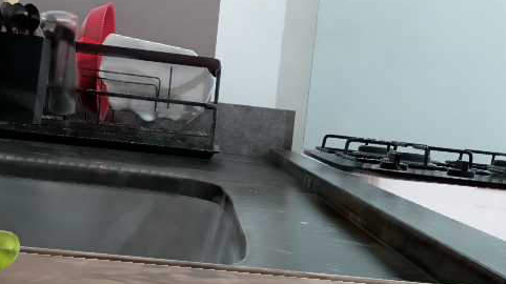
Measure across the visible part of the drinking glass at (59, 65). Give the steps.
True span ~ 16.3 cm
Edge pixels: (58, 10), (60, 114)
Apparent span = sqrt((60 - 58)**2 + (114 - 10)**2) = 104 px
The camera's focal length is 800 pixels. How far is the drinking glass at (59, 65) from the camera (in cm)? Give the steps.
Depth = focal length * true span / apparent span = 800 * 16.3 / 104 = 125.4 cm
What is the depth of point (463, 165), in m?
1.055
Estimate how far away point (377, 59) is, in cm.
156.6
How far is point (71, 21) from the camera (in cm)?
120.9
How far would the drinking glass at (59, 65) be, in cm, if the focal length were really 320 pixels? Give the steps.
Depth = focal length * true span / apparent span = 320 * 16.3 / 104 = 50.2 cm
